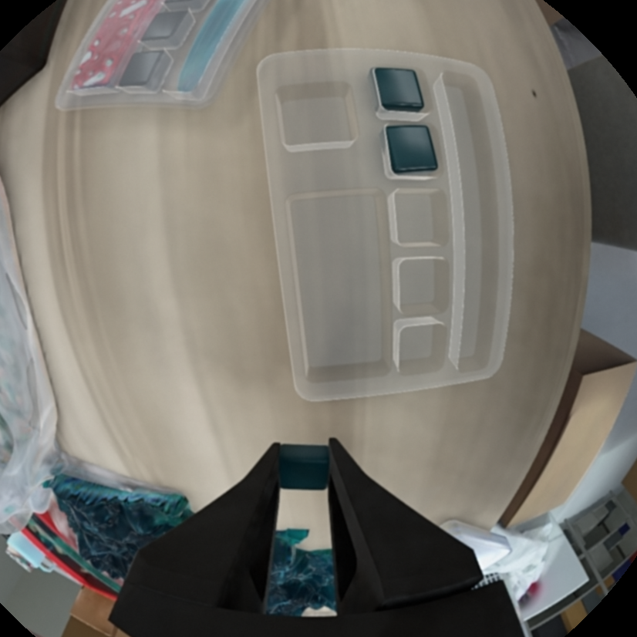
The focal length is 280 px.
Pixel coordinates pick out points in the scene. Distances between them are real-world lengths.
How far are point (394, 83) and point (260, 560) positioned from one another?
7.19 inches

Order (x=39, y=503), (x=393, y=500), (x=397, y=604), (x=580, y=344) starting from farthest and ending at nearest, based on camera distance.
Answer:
1. (x=580, y=344)
2. (x=39, y=503)
3. (x=393, y=500)
4. (x=397, y=604)

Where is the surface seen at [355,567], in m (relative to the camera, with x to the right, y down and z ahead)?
(0.014, 0.081, 0.065)

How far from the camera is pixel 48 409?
126 millimetres

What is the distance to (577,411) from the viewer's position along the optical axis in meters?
0.593

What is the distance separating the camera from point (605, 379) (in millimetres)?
566

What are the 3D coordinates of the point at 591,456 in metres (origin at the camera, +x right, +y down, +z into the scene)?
(1.192, 0.568, 0.695)

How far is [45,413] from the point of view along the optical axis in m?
0.123

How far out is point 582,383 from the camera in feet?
1.838

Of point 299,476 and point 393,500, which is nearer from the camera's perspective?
point 393,500

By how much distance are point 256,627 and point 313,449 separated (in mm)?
77

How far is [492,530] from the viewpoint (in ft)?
2.676

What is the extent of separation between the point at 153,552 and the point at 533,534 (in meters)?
1.588

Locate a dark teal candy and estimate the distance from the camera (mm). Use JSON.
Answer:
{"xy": [296, 463], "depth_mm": 95}

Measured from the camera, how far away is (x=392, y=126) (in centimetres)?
8.9

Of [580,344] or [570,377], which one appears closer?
[570,377]

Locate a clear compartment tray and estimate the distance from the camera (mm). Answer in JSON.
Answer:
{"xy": [446, 242], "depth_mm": 102}

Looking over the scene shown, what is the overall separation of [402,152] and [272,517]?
0.470 ft

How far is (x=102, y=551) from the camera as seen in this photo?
0.496 ft
